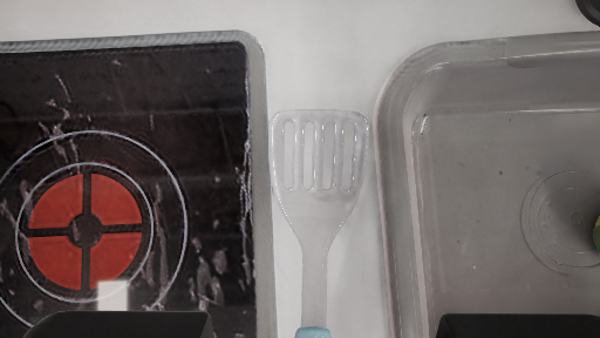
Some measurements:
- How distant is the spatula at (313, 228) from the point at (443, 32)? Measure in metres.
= 0.123
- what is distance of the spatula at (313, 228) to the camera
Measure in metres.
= 0.162
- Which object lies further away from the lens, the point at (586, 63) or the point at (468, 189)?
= point at (468, 189)
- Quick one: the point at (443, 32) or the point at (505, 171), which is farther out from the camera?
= point at (505, 171)
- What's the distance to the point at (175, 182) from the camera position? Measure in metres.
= 0.202
